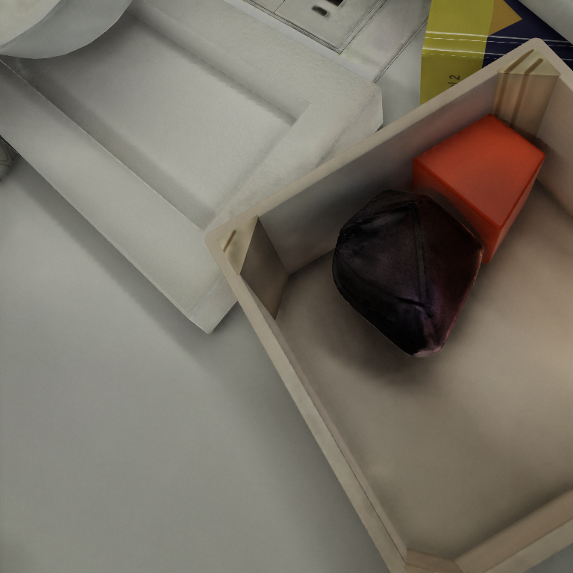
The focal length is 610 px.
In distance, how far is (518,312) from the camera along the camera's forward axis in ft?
0.757

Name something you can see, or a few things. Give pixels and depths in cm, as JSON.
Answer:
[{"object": "dark purple toy", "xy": [426, 286], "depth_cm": 21.0}]

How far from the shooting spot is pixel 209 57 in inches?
11.14

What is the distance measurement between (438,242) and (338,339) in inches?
2.23

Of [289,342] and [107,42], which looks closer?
[289,342]

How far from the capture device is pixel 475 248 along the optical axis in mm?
218

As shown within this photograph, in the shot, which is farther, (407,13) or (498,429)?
(407,13)

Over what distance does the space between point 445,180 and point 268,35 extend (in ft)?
0.359

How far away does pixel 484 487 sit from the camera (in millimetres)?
214

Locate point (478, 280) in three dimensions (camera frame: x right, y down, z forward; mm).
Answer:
(75, -2, 237)

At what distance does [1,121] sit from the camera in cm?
27.8

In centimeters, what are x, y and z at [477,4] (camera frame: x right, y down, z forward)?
(7.2, -10.7, 23.0)

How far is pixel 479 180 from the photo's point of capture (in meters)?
0.212

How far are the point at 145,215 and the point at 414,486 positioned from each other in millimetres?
148

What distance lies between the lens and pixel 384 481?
22.0 centimetres

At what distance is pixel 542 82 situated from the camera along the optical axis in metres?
0.200

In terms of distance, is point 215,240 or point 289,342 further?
point 289,342

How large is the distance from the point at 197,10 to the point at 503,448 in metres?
0.228
